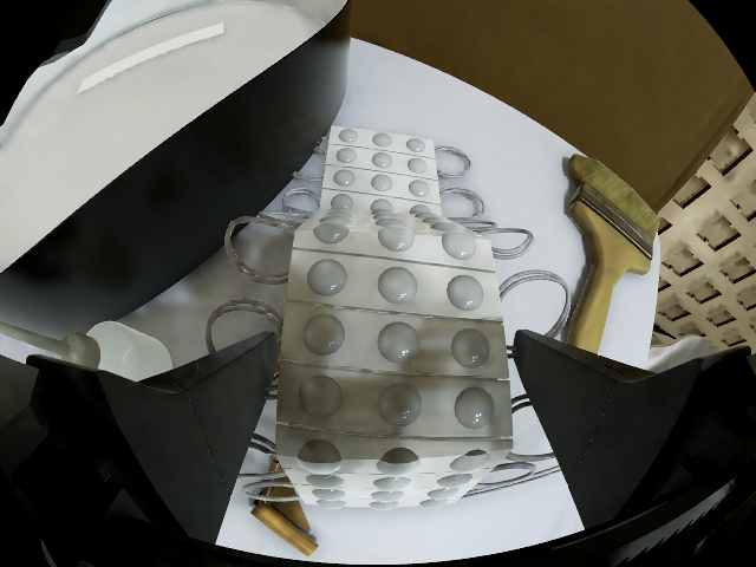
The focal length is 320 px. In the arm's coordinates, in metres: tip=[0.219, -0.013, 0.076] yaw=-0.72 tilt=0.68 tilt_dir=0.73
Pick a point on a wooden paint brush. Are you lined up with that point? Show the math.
Wooden paint brush: at (621, 228)
Where the gripper would land if lowered straight down: (379, 366)
Offset right in the picture ≈ 0.194 m
Offset up in the picture ≈ 0.094 m
Picture right, in the arm's axes = (cos(yaw), sin(yaw)) = (cos(-0.72), sin(-0.72)) = (0.752, -0.659)
Picture up, in the arm's axes = (-sin(yaw), cos(yaw)) = (0.659, 0.752)
Move = offset right × picture right + offset up × picture up = 0.194 × (0.752, -0.659) + 0.094 × (0.659, 0.752) = (0.208, -0.057) m
Target = tip + move = (0.219, -0.013) + (0.208, -0.057) = (0.427, -0.070) m
Length of the move = √(0.208² + (-0.057)²) = 0.216 m
Lined up (within 0.02 m)? 0.216 ≥ 0.02, so no
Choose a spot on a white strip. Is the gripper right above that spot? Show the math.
White strip: at (129, 63)
Where the gripper would land if lowered straight down: (379, 366)
Offset right in the picture ≈ -0.306 m
Offset up in the picture ≈ 0.323 m
Picture right, in the arm's axes = (cos(yaw), sin(yaw)) = (cos(-0.72), sin(-0.72)) = (0.752, -0.659)
Picture up, in the arm's axes = (-sin(yaw), cos(yaw)) = (0.659, 0.752)
Move = offset right × picture right + offset up × picture up = -0.306 × (0.752, -0.659) + 0.323 × (0.659, 0.752) = (-0.017, 0.445) m
Target = tip + move = (0.219, -0.013) + (-0.017, 0.445) = (0.202, 0.432) m
Length of the move = √((-0.017)² + 0.445²) = 0.445 m
Lined up (within 0.02 m)? 0.445 ≥ 0.02, so no
